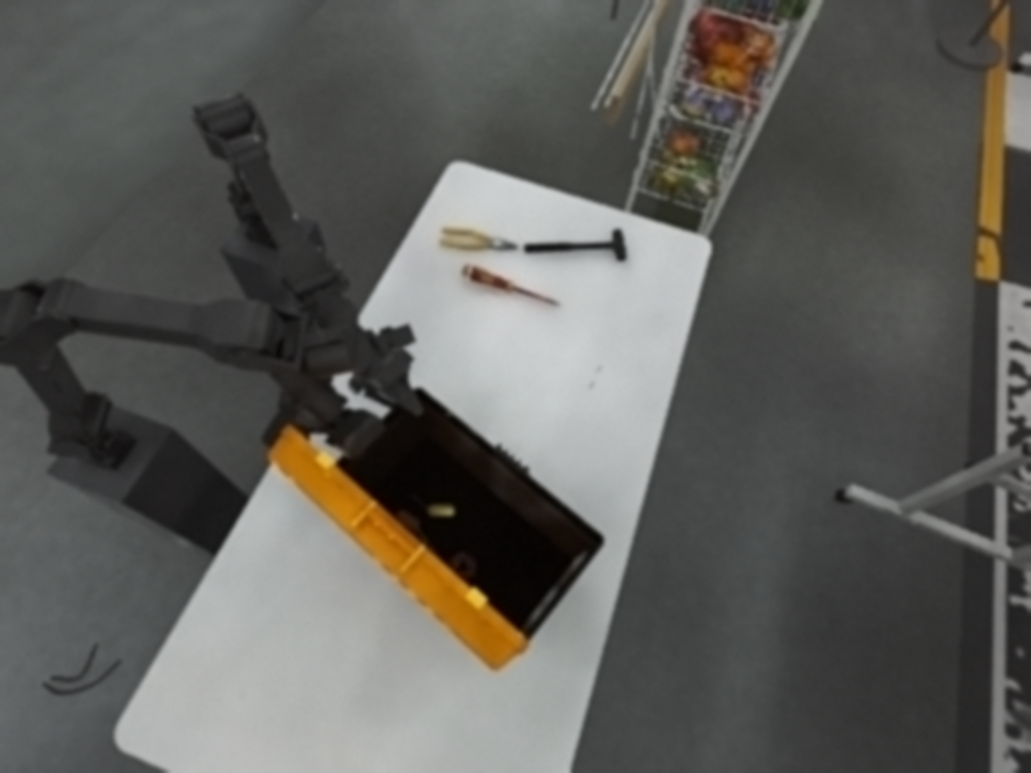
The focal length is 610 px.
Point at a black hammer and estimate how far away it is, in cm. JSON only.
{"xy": [619, 248], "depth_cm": 123.3}
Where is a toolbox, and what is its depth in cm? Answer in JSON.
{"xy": [500, 520], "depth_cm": 98.0}
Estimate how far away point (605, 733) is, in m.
1.511
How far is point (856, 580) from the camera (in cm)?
171.8
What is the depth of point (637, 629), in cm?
162.8
